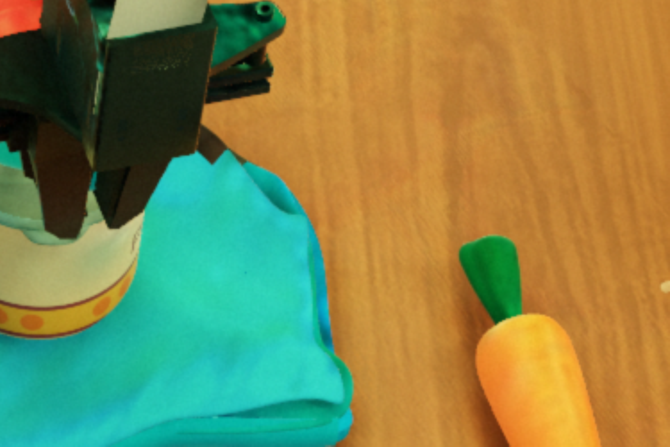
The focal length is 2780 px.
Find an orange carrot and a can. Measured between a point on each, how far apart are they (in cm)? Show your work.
Orange carrot: pixel (538, 394), depth ≈ 82.0 cm
Can: pixel (13, 299), depth ≈ 81.9 cm
Gap in the image plane ≈ 15.7 cm
Depth gap = 82.0 − 81.9 = 0.1 cm
Distance = √(gap in the image plane² + depth gap²) = √(15.7² + 0.1²) = 15.7 cm
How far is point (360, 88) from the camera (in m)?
0.930
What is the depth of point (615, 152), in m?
0.920
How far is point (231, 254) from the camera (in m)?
0.855
